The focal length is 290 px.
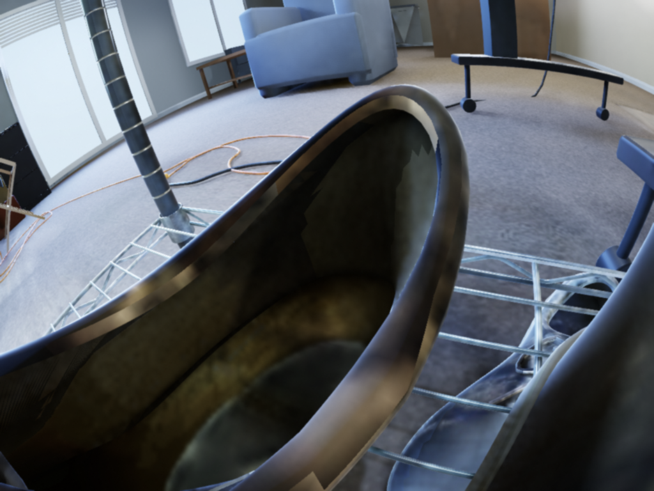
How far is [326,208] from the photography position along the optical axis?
91 millimetres

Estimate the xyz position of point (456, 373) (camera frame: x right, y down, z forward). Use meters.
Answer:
(0.121, 0.119, 0.238)

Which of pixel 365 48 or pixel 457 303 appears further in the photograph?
pixel 365 48

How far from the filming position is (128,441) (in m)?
0.074

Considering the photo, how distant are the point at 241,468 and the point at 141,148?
0.894 feet

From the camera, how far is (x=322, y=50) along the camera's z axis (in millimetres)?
1333

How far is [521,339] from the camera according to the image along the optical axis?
0.798ft

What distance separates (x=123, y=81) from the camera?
193mm

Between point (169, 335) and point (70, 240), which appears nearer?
point (169, 335)

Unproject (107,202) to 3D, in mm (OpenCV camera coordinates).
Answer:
(-812, -157, 869)

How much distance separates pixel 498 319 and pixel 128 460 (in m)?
0.324

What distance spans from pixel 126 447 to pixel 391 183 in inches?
5.15

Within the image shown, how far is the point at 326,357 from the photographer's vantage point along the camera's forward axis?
0.300 ft

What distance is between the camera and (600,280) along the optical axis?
0.553ft

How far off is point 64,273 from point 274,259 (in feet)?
2.629

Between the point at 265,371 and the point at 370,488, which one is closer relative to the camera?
the point at 265,371

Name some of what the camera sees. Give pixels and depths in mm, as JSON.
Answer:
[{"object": "wire shoe rack", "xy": [175, 213], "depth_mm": 276}]

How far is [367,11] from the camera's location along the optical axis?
1.218m
